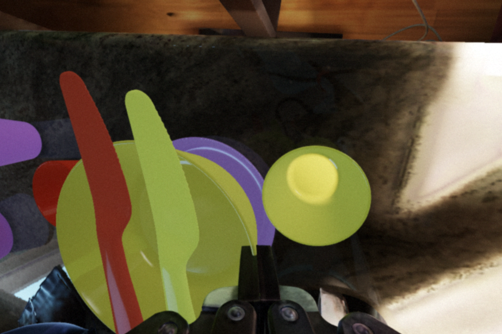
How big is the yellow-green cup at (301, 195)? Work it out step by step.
Physical span ≈ 7.7 cm
Opposite edges: (262, 195), (370, 195)
Span in the image = 370 − 262 = 108 px
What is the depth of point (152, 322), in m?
0.06
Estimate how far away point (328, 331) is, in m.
0.07
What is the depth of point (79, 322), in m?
0.40
